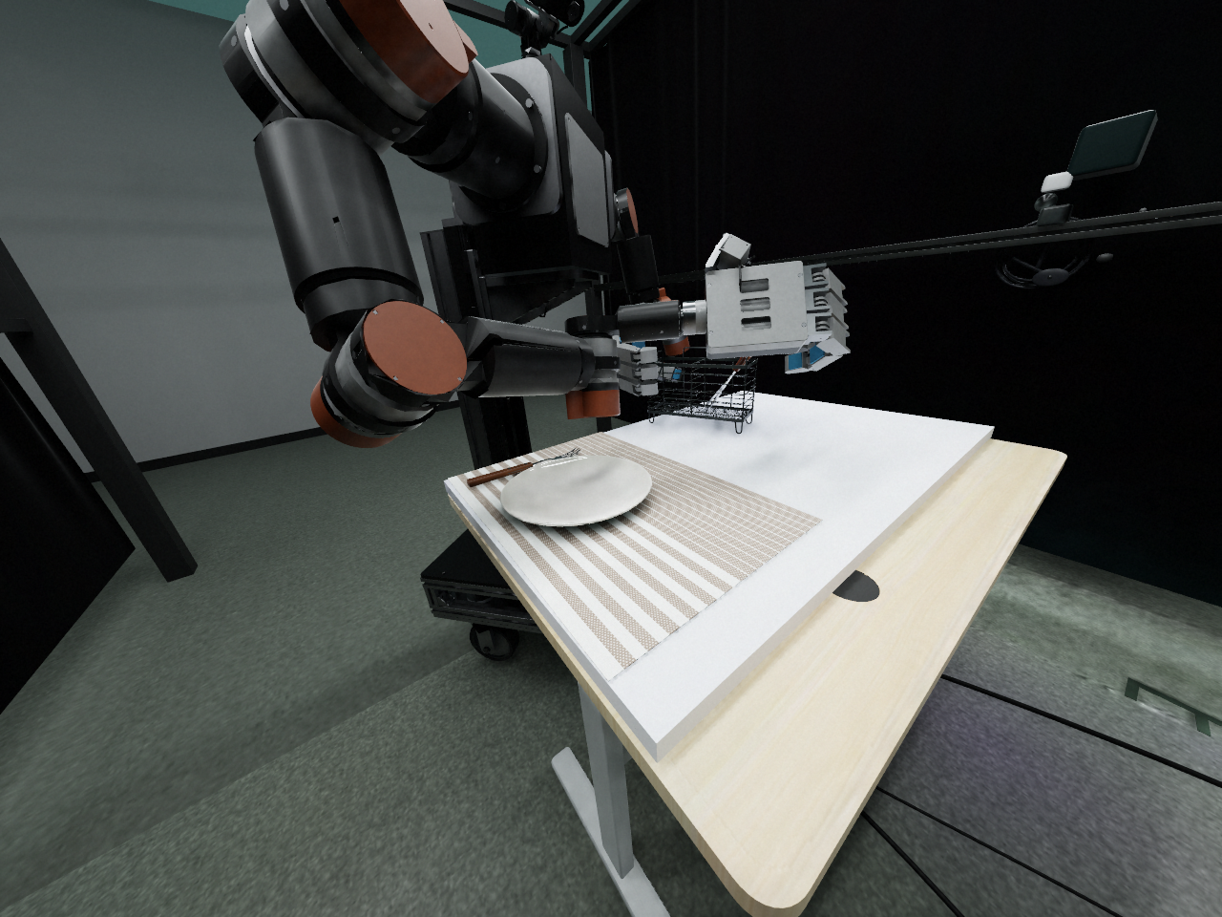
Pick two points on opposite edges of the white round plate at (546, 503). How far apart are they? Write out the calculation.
True span ≈ 19.9 cm
Edges: (500, 500), (651, 481)
Apparent span = sqrt((651 - 500)^2 + (500 - 481)^2) = 152 px
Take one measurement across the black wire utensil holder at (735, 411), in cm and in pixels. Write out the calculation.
True span ≈ 20.3 cm
Edges: (659, 382), (754, 394)
Apparent span = sqrt((754 - 659)^2 + (394 - 382)^2) = 96 px
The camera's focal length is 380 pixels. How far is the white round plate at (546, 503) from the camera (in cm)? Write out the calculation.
Depth = focal length * true span / apparent span = 380 * 19.9 / 152 = 49.7 cm
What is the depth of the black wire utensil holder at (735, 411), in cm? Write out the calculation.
Depth = focal length * true span / apparent span = 380 * 20.3 / 96 = 80.4 cm
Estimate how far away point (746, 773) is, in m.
0.225
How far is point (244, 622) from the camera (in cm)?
133.4
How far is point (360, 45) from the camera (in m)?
0.307
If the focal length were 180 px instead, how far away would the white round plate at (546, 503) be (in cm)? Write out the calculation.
Depth = focal length * true span / apparent span = 180 * 19.9 / 152 = 23.6 cm
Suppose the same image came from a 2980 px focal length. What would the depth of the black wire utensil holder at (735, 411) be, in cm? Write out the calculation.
Depth = focal length * true span / apparent span = 2980 * 20.3 / 96 = 630.1 cm
